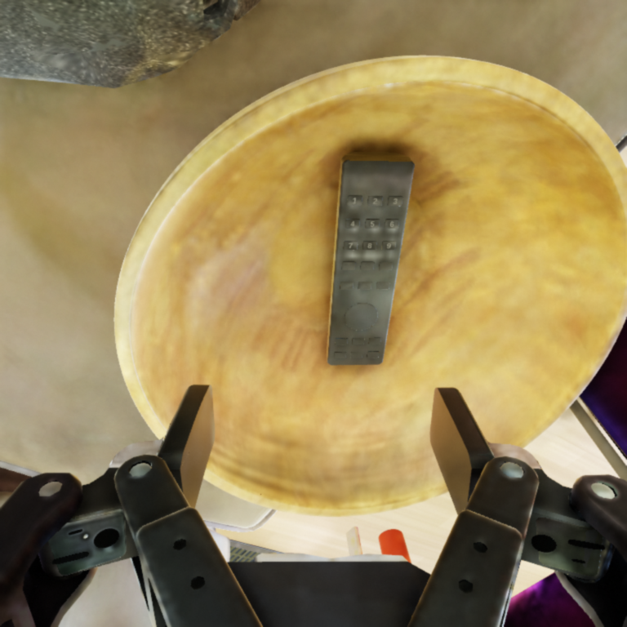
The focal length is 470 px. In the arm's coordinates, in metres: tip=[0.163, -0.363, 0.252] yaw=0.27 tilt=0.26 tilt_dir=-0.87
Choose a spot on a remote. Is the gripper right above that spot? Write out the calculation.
Remote: at (363, 323)
Going straight down, the gripper lands at: (288, 200)
Offset right in the image ≈ 0.050 m
Offset up in the image ≈ -0.082 m
Image right, in the arm's axes = (cos(yaw), sin(yaw)) = (cos(0.27), sin(0.27)) = (0.964, 0.267)
Image up, in the arm's axes = (-sin(yaw), cos(yaw)) = (-0.267, 0.964)
Move = offset right × image right + offset up × image up = 0.050 × (0.964, 0.267) + (-0.082) × (-0.267, 0.964) = (0.070, -0.066) m
New position = tip + move = (0.163, -0.363) + (0.070, -0.066) = (0.233, -0.429) m
Length of the move = √(0.070² + (-0.066)²) = 0.096 m
Lined up (within 0.02 m)? 0.096 ≥ 0.02, so no
